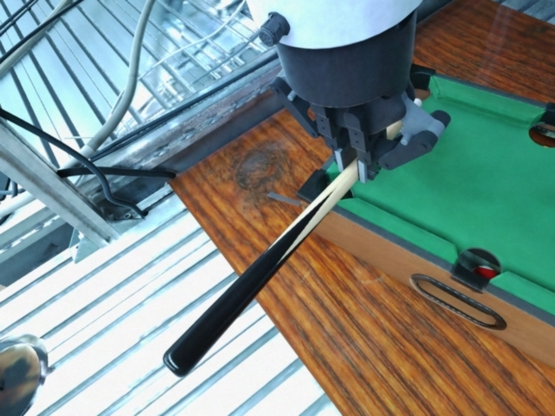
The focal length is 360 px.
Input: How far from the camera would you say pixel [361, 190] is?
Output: 375 mm.
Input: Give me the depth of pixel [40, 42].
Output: 643 mm.
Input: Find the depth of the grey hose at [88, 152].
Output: 415 mm.
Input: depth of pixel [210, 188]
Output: 484 mm.
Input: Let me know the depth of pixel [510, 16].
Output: 571 mm.
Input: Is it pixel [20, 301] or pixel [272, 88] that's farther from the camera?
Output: Pixel [20, 301].
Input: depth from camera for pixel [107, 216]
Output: 451 mm.
